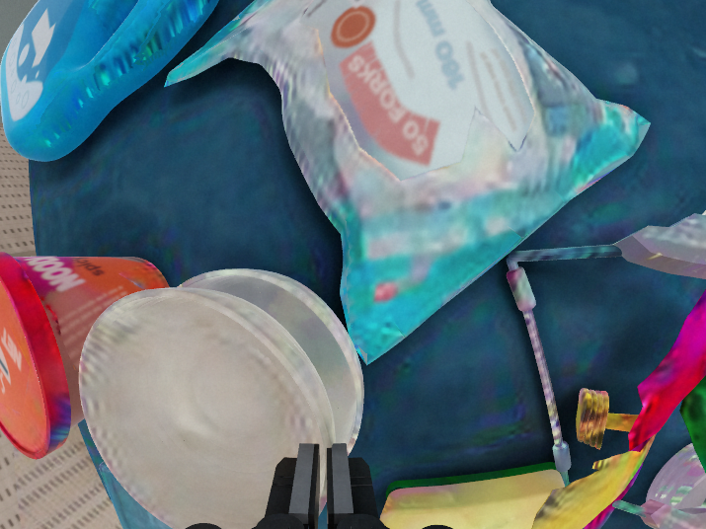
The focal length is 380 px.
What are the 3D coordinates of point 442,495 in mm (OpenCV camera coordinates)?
(55, 135, 189)

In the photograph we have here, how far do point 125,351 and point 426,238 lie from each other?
15.1 centimetres

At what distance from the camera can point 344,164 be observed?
6.53 inches

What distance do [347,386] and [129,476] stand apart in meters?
0.124

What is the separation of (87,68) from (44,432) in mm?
205

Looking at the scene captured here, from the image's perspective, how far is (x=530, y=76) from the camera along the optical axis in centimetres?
14.0

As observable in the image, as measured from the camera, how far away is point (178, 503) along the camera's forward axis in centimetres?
14.7

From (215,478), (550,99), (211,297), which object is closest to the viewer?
(211,297)

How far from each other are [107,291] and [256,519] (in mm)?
144

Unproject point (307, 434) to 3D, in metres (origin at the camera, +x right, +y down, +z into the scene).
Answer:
(-0.020, 0.076, 0.157)

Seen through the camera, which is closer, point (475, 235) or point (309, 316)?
point (475, 235)

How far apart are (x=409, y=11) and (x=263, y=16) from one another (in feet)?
0.273

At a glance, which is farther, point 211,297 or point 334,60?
point 334,60

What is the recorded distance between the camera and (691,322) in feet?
0.405

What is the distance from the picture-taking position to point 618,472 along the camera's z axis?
0.125 metres

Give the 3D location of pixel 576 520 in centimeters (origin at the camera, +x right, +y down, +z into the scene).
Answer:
(9.9, 10.8, 11.7)

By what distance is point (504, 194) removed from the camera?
0.162 metres

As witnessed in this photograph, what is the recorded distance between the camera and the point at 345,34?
0.149 meters

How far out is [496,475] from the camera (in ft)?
0.635

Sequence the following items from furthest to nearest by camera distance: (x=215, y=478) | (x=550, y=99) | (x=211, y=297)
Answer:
(x=215, y=478) > (x=550, y=99) > (x=211, y=297)

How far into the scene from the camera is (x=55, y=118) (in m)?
0.183

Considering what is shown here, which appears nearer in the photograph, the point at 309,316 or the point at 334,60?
the point at 334,60

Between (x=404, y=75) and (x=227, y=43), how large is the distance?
0.107 metres
